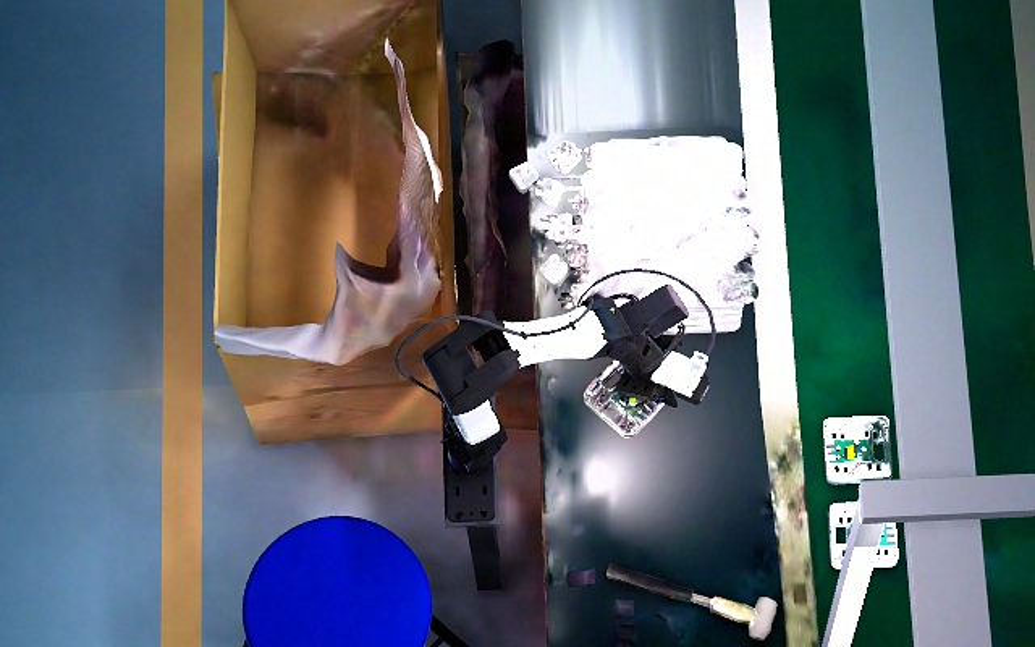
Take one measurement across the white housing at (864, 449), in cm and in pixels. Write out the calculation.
Real size ≈ 10.1 cm
Edge pixels: (825, 451), (890, 448)
Size in the image = √((890 − 825)² + (451 − 448)²) = 65 px
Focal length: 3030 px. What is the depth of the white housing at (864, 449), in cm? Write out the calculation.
Depth = focal length × real size ÷ size in the image = 3030 × 10.1 ÷ 65 = 470.8 cm
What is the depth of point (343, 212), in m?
5.066
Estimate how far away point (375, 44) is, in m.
5.064
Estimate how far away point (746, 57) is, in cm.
472.8
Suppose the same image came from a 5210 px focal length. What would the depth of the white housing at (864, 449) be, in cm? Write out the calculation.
Depth = focal length × real size ÷ size in the image = 5210 × 10.1 ÷ 65 = 809.6 cm
